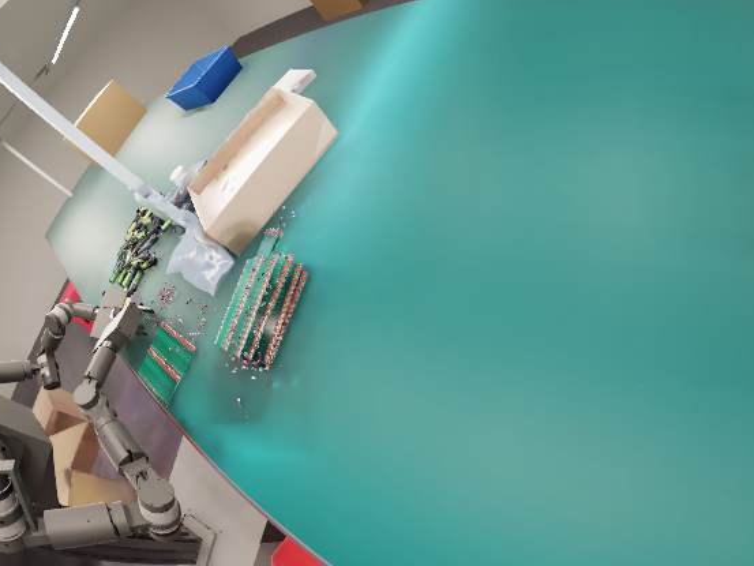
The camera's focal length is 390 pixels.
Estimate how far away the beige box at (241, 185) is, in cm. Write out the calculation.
Real size ~ 40.2 cm
Endpoints: (204, 231), (312, 101)
Size in pixels = sqrt((312 - 204)**2 + (231 - 101)**2) = 169 px
Distance from the camera = focal length * real size / size in pixels = 390 * 40.2 / 169 = 92.8 cm
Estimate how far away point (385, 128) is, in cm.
89.4
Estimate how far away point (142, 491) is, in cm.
51.2
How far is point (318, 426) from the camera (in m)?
0.579
